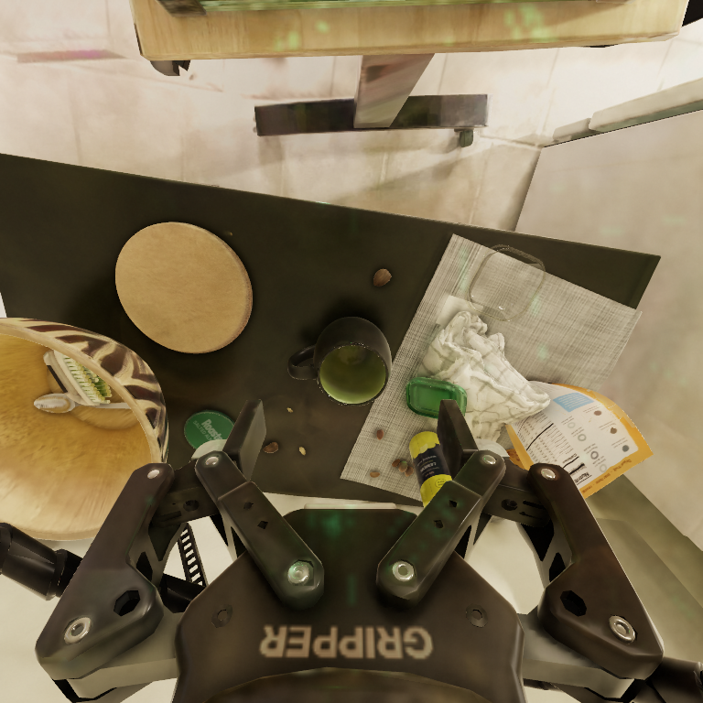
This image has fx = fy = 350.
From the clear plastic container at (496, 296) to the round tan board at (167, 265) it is 18 inches.
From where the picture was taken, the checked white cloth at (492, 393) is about 19 inches away.
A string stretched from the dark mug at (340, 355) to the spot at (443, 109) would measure 31 inches.
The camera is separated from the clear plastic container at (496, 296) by 20 inches.
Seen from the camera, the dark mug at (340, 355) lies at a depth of 21 inches.
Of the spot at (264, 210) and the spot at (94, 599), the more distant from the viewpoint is the spot at (264, 210).
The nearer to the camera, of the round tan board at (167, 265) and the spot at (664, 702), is the spot at (664, 702).
